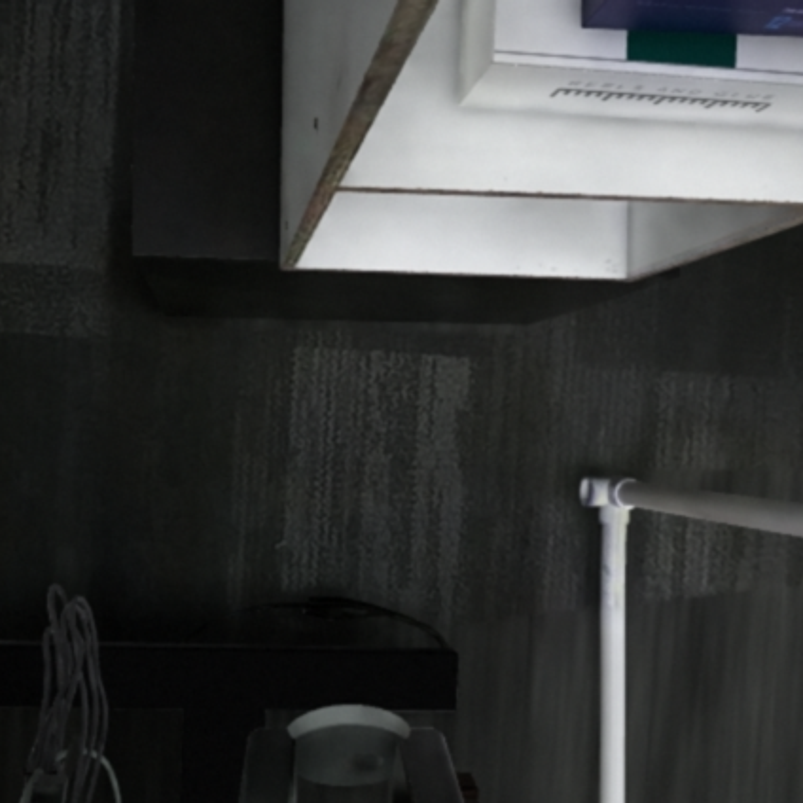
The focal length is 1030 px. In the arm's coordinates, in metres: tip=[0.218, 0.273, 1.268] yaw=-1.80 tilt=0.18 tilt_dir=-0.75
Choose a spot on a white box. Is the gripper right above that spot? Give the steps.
White box: at (586, 63)
Spot straight below the gripper: (227, 460)
Gap right in the image ~ 0.163 m
Gap up in the image ~ 0.229 m
Image right, in the arm's axes = (cos(yaw), sin(yaw)) = (cos(-1.80), sin(-1.80)) = (-0.227, -0.974)
Image up, in the arm's axes = (-sin(yaw), cos(yaw)) = (0.974, -0.227)
Move = gap right * image right + gap up * image up = 0.163 * (-0.227, -0.974) + 0.229 * (0.974, -0.227) = (0.186, -0.211) m
Target = tip + move = (0.218, 0.273) + (0.186, -0.211) = (0.404, 0.062) m
Length of the move = sqrt(0.186**2 + (-0.211)**2) = 0.281 m
Lined up (within 0.02 m)? 0.281 >= 0.02, so no
